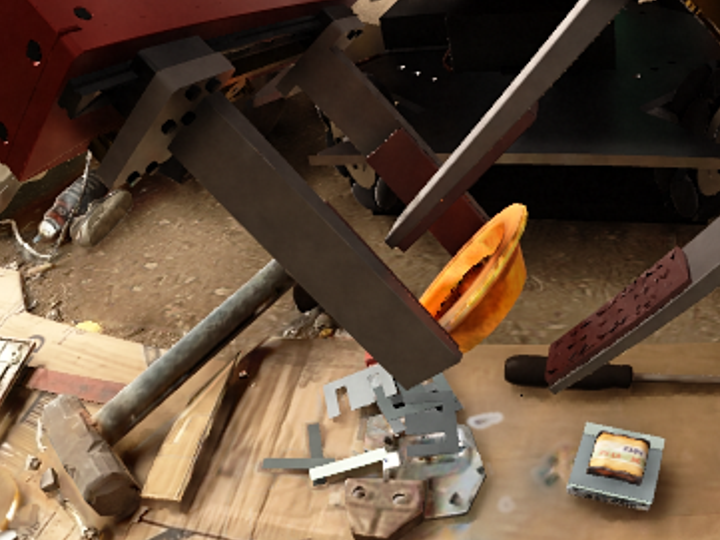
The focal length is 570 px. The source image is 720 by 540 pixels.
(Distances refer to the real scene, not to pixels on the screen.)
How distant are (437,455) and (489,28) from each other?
0.36 metres

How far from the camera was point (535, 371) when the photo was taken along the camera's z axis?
35.6 cm

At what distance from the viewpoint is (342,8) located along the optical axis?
0.20 m

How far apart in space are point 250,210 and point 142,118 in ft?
0.12

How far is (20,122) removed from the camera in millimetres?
106

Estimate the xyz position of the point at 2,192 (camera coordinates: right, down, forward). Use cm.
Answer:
(-50.2, -10.5, 68.2)

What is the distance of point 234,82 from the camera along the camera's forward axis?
0.560ft

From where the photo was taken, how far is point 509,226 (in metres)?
0.17

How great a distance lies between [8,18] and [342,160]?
326 mm

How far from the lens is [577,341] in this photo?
0.543ft

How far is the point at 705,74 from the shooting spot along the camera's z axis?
1.237 feet

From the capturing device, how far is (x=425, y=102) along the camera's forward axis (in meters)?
0.46

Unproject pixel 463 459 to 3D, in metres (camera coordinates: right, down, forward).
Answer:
(0.065, 0.116, 0.332)

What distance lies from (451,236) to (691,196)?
30.7cm

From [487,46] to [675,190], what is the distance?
0.21 metres

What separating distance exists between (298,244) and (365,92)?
8.2 cm

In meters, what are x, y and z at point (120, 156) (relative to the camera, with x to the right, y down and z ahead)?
(-0.057, -0.027, 0.124)

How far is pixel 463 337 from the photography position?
0.536 feet
